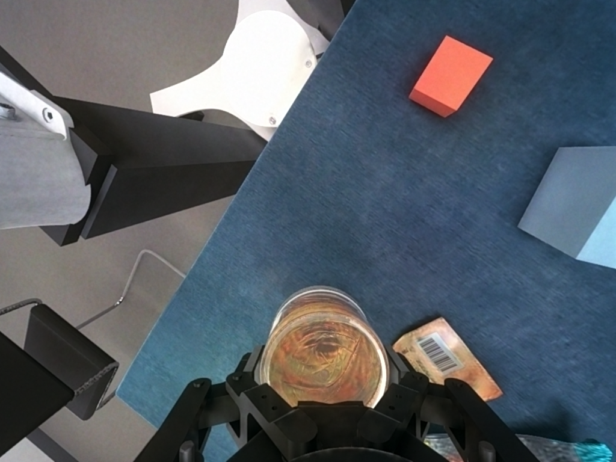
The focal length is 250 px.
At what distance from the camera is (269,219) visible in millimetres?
282

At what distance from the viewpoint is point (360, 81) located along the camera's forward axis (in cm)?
21.9

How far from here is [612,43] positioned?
0.173 metres

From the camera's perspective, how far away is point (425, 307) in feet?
0.870

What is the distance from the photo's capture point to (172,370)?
408 millimetres

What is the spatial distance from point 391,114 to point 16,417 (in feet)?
3.699

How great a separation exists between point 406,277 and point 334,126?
169 mm

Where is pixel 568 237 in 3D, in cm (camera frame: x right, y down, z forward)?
(17.5, 0.5, 16.7)

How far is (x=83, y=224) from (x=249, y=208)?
27.0 cm

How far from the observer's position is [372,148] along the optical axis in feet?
0.763

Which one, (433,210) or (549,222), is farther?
(433,210)

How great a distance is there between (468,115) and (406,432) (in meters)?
0.227

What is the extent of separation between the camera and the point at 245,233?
0.295 m

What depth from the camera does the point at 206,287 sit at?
1.104 feet

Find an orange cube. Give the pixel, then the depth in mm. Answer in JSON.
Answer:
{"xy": [455, 76], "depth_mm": 173}

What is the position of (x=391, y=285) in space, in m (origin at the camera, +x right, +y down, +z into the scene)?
(0.090, 0.059, 0.268)

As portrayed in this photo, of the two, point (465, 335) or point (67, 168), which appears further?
point (67, 168)

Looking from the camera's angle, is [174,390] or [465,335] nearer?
[465,335]
